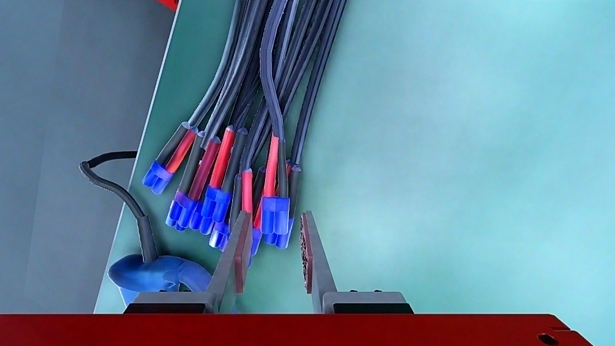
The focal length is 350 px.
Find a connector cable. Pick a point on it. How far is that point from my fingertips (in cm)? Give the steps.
Where the fingertips would meet: at (276, 227), depth: about 20.5 cm
Connector cable: at (281, 203), depth: about 22.4 cm
Ahead = object depth - fingertip depth = 22.4 - 20.5 = 1.9 cm
Right of the fingertips: about 0.3 cm
Down from the fingertips: about -1.4 cm
Total distance = sqrt(ahead^2 + right^2 + down^2) = sqrt(1.9^2 + 0.3^2 + (-1.4)^2) = 2.4 cm
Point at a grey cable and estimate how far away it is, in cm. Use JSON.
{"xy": [270, 93], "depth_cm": 20.8}
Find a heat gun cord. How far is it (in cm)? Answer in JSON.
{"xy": [85, 166], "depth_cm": 27.4}
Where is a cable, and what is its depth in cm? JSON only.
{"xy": [221, 72], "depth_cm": 22.2}
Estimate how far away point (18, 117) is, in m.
1.282
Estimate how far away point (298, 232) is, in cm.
24.9
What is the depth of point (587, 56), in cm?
16.9
